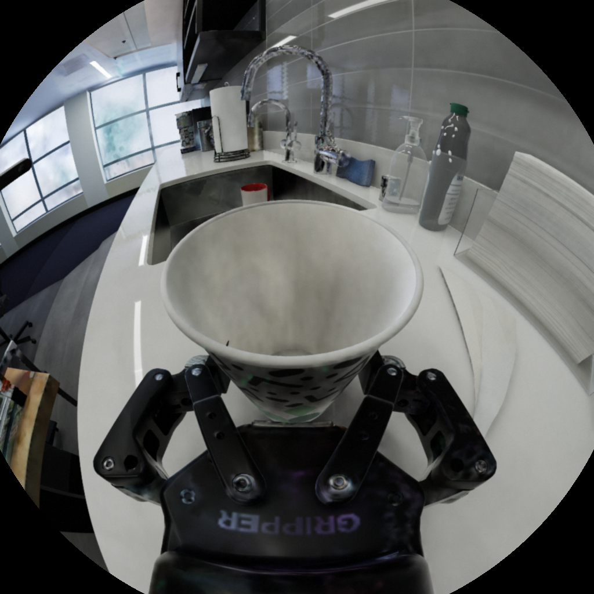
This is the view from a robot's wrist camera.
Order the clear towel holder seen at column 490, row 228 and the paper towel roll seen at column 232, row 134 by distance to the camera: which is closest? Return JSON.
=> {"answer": "clear towel holder"}
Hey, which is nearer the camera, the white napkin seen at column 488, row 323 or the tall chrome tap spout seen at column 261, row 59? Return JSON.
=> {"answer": "white napkin"}
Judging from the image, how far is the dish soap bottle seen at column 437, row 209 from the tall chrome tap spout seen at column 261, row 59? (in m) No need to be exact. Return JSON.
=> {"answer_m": 0.56}
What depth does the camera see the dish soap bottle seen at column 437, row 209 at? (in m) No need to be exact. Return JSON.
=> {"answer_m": 0.30}
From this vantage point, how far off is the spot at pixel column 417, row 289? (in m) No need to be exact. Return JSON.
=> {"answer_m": 0.06}
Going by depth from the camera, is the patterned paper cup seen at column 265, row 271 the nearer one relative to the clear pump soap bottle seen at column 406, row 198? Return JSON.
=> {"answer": true}
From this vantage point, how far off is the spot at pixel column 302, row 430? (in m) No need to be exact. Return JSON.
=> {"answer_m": 0.07}
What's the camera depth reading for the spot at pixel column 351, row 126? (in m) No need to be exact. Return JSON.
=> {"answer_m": 0.49}
